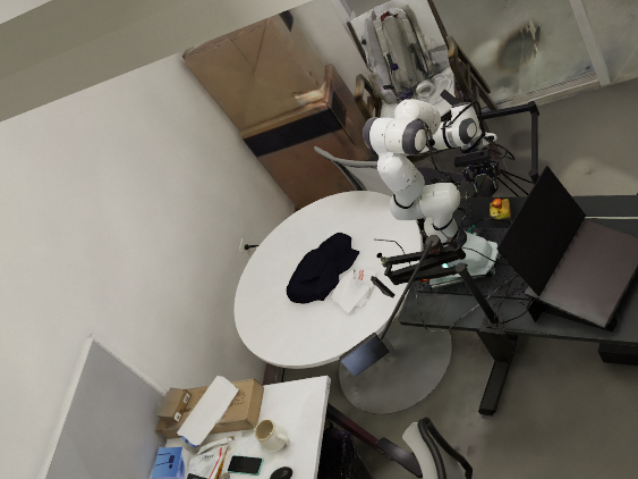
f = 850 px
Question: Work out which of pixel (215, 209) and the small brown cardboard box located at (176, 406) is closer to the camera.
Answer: The closer one is the small brown cardboard box located at (176, 406).

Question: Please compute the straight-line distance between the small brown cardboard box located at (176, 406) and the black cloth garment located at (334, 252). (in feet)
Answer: roughly 3.0 feet

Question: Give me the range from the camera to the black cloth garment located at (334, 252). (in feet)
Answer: Depth: 11.9 feet.

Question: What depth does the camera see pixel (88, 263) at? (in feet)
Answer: Its depth is about 11.1 feet.

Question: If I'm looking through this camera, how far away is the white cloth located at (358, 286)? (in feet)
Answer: Roughly 11.3 feet.

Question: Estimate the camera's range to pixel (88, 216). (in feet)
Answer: I'd estimate 11.3 feet.

